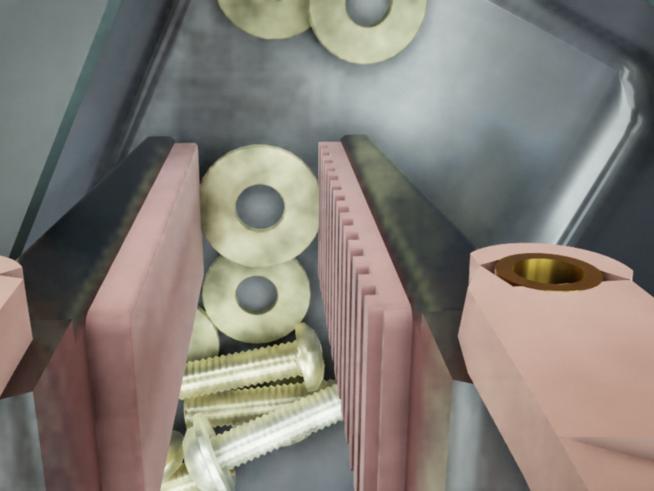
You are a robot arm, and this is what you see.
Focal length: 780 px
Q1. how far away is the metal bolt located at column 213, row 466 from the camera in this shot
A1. 11.6 centimeters

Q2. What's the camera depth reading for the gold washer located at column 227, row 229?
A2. 10.9 centimeters

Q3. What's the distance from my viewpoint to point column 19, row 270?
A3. 4.5 centimeters

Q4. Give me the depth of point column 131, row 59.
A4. 10.4 centimeters

